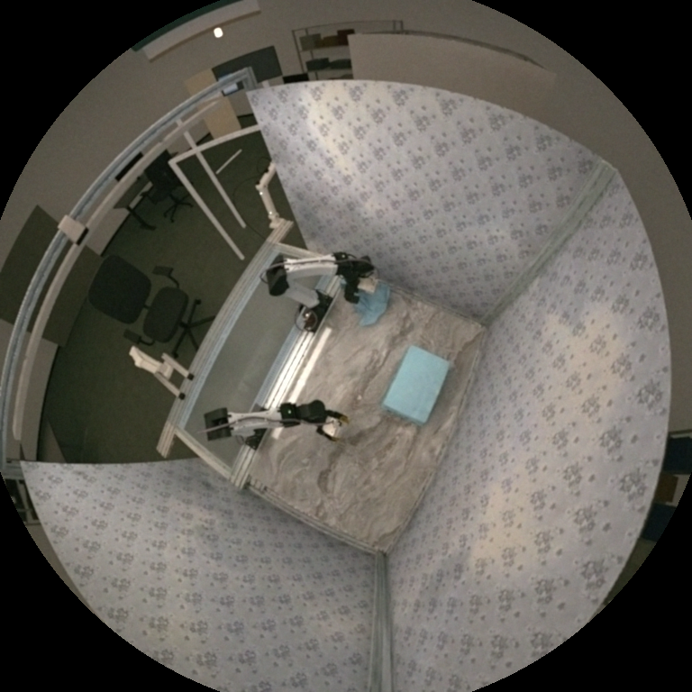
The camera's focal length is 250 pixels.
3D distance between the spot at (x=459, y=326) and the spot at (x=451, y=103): 931 mm.
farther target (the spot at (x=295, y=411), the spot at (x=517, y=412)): The spot at (x=295, y=411).
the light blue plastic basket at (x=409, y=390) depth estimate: 962 mm.
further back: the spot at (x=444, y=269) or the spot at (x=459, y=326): The spot at (x=459, y=326).
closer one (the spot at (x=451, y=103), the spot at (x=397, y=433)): The spot at (x=451, y=103).
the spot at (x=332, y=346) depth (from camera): 1149 mm.
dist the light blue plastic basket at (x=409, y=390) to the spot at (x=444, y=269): 511 mm.
